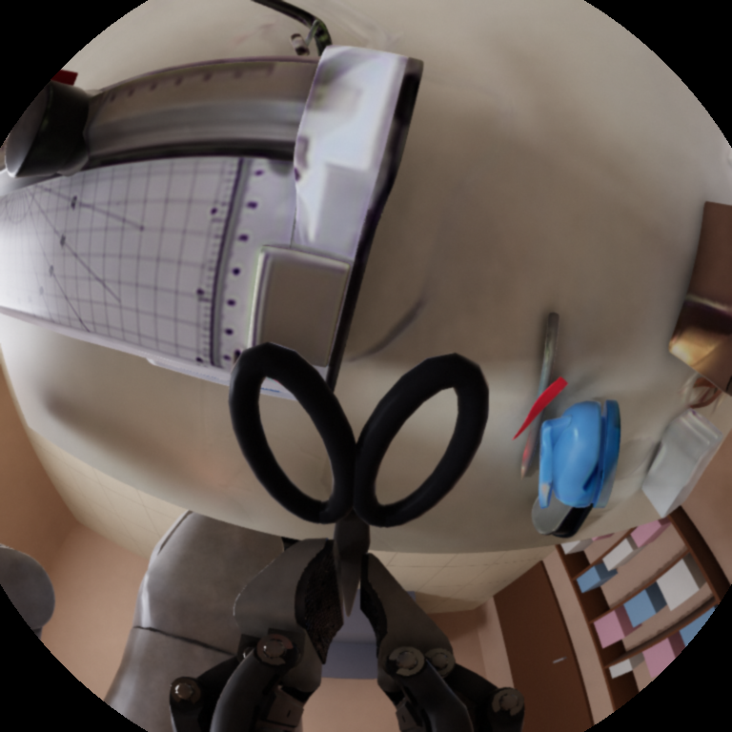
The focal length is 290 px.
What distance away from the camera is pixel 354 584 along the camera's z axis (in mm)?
109

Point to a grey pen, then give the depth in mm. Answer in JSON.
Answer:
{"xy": [547, 363], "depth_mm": 163}

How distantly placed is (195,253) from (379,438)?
0.080m

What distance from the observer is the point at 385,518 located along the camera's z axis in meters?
0.080

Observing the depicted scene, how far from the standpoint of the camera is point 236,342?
9.2cm

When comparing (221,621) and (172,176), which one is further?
(221,621)

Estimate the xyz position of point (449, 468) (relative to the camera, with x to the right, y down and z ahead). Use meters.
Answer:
(0.022, 0.026, 0.071)

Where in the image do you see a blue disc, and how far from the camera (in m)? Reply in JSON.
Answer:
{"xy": [564, 467], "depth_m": 0.157}

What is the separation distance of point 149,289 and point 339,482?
0.092 metres

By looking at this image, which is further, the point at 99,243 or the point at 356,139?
the point at 99,243

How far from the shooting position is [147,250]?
0.077 m

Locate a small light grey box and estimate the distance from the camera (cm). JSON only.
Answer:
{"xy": [677, 458], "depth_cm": 18.7}

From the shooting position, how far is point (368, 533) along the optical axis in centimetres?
8.9

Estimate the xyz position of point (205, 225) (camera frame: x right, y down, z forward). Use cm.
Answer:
(-5.1, -4.4, 7.6)

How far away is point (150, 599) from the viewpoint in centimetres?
17.5

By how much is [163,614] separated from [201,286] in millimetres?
324

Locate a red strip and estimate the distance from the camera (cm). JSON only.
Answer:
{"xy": [539, 402], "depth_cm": 17.1}

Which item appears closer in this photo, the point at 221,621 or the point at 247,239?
the point at 247,239

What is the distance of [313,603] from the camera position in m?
0.062

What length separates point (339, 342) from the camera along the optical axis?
0.093 meters

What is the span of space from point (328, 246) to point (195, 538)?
36.6 centimetres
